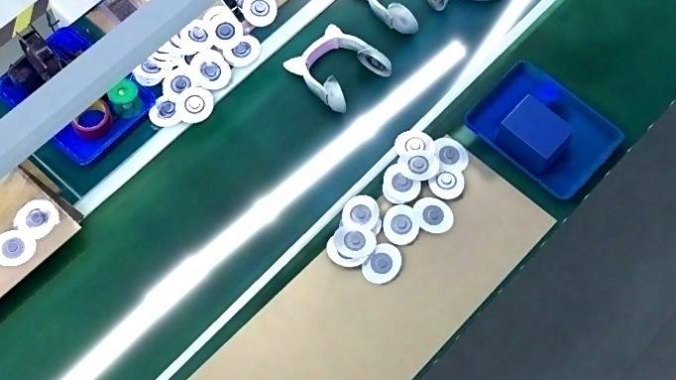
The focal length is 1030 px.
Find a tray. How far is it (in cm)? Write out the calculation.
Location: (540, 145)
Opposite edges: (492, 88), (596, 170)
Apparent size = √((596 - 492)² + (170 - 88)²) = 132 px
Physical size ≈ 32.0 cm
Distance from the camera = focal length · physical size / apparent size = 1030 · 32.0 / 132 = 249.7 cm
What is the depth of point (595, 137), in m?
2.482
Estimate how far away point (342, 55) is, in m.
2.568
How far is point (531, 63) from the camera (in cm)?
253.8
